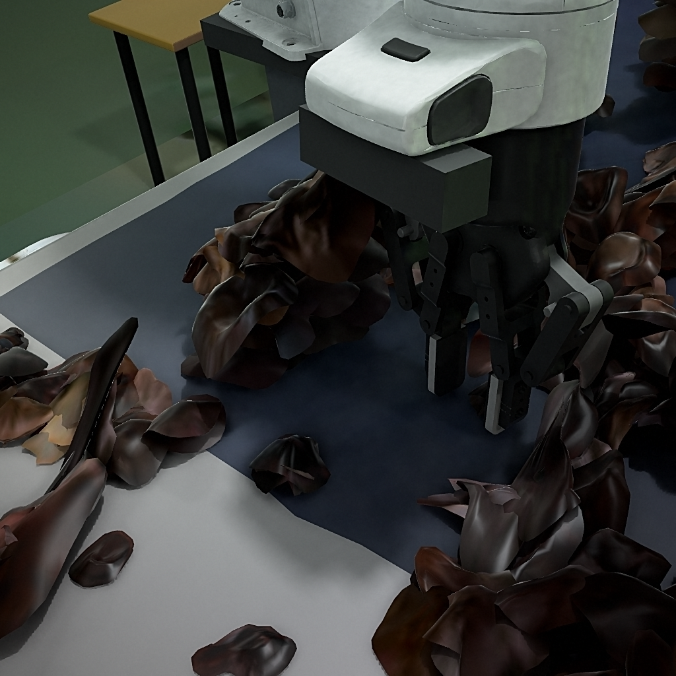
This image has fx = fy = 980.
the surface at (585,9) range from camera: 37.4 centimeters
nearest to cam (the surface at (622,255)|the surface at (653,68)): the surface at (622,255)
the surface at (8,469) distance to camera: 53.6 centimeters
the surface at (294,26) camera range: 89.4 centimeters
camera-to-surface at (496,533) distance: 44.9 centimeters
